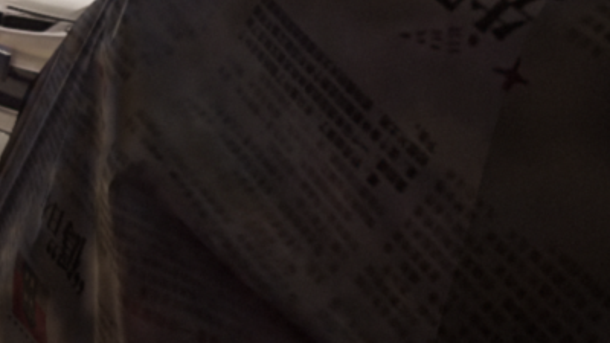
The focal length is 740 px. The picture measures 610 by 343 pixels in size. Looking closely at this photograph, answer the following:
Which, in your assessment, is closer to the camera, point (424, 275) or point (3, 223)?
point (424, 275)

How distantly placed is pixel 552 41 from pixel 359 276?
0.078 metres

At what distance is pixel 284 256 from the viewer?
20.6cm

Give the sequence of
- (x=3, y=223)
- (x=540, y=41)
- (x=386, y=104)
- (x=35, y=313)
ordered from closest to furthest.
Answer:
(x=540, y=41) < (x=386, y=104) < (x=35, y=313) < (x=3, y=223)

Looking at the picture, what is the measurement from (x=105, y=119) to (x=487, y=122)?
0.123 meters

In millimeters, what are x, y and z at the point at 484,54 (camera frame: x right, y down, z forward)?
(43, -28, 178)

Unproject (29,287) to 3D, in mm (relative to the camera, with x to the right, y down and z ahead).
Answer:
(-109, 46, 291)

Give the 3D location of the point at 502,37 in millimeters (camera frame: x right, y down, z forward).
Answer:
(47, -32, 175)

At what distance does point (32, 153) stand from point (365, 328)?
20.7 cm

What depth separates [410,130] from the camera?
0.190 m

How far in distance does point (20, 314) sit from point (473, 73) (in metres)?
0.222

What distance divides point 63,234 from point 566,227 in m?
0.184

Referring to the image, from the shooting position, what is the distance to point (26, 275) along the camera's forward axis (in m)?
0.294

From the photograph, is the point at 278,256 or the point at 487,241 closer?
the point at 487,241

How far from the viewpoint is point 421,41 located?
0.188 meters

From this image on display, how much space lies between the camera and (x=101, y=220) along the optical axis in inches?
9.09

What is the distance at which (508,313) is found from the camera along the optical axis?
0.578ft

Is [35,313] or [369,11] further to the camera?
[35,313]

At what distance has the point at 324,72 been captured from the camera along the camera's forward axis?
20.7 cm

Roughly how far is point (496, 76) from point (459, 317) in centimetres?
5.9

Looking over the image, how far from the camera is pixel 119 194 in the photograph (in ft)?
0.705

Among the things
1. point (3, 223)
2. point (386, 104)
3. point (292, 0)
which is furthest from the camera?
point (3, 223)

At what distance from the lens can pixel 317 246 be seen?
0.207 m
